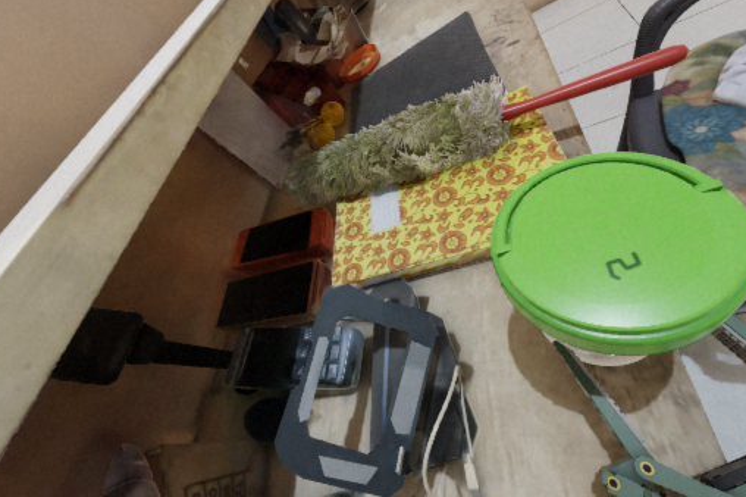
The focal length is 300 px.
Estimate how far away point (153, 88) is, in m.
0.232
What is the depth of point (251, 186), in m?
0.651
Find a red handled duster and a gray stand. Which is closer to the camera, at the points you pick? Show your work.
Red handled duster: at (445, 144), depth ≈ 36.4 cm
Gray stand: at (391, 306), depth ≈ 29.6 cm
Compare the depths: 29.6 < 36.4
Answer: gray stand
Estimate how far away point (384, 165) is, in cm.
41.6
